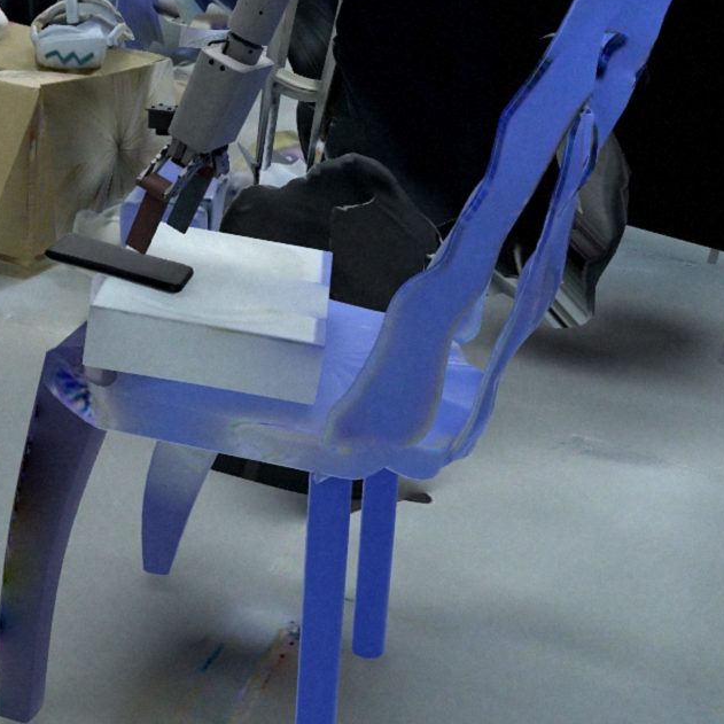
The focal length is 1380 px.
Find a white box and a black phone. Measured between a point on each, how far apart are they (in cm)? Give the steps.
White box: pixel (239, 345), depth ≈ 120.0 cm
Black phone: pixel (76, 251), depth ≈ 128.9 cm
Difference in the image plane ≈ 17.8 cm
Depth difference = 128.9 − 120.0 = 8.9 cm
Total distance = √(difference in the image plane² + depth difference²) = √(17.8² + 8.9²) = 19.9 cm
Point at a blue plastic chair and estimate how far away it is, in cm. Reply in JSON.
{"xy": [366, 409], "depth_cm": 117.2}
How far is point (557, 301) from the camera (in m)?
2.04
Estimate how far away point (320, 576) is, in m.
1.25
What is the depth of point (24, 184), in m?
2.56
